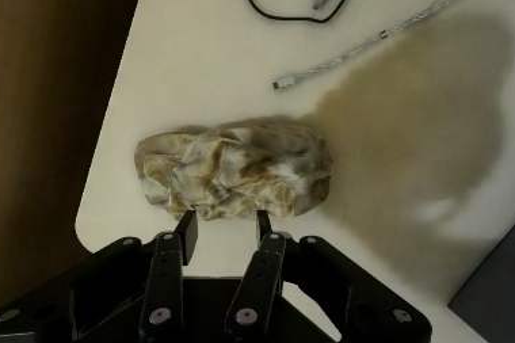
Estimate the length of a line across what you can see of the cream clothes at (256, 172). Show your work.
Actual size ≈ 23.9 cm
Opposite edges: (139, 181), (330, 167)
Apparent size = √((330 - 139)² + (181 - 167)²) = 192 px
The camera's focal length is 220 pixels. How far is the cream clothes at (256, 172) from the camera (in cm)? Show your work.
Depth = focal length · actual size / apparent size = 220 · 23.9 / 192 = 27.4 cm
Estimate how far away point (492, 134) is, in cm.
29.4
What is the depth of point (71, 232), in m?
0.479
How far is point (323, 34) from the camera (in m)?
0.275
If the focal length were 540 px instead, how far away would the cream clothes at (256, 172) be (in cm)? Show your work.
Depth = focal length · actual size / apparent size = 540 · 23.9 / 192 = 67.2 cm
